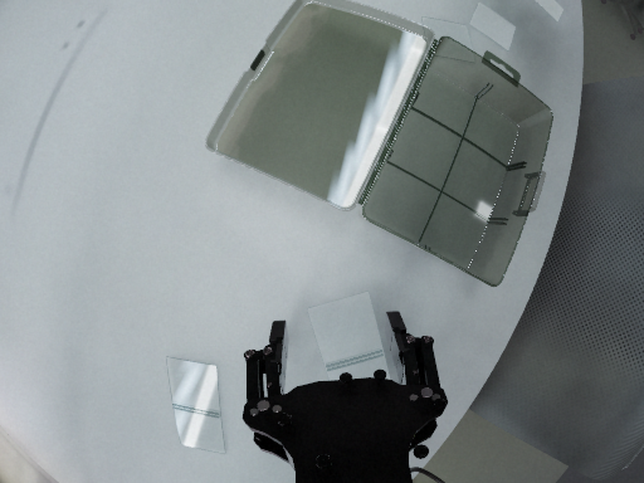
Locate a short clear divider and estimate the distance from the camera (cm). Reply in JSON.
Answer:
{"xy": [505, 37], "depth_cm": 21.8}

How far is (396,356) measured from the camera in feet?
0.486

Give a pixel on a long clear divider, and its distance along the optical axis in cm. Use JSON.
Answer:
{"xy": [195, 420], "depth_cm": 23.1}

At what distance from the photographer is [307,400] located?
116 mm

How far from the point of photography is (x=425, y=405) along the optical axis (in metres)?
0.108

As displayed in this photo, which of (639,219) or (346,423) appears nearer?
(346,423)

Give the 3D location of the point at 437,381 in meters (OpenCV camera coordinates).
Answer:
(0.055, 0.067, 0.122)

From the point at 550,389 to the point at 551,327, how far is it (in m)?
0.066

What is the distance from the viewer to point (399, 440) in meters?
0.094

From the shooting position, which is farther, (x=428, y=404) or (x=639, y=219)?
(x=639, y=219)

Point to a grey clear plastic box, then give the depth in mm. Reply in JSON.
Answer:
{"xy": [482, 140], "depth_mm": 224}

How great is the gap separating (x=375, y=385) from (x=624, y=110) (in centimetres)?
39.9

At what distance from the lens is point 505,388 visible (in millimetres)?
230

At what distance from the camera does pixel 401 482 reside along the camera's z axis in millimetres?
78

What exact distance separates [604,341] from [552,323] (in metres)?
0.063

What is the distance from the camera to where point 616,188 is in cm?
20.4

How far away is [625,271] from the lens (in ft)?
0.589

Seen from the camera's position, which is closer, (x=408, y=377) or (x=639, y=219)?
(x=408, y=377)

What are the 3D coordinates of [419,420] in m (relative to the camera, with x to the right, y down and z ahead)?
(0.040, 0.074, 0.101)

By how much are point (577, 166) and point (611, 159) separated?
50 millimetres
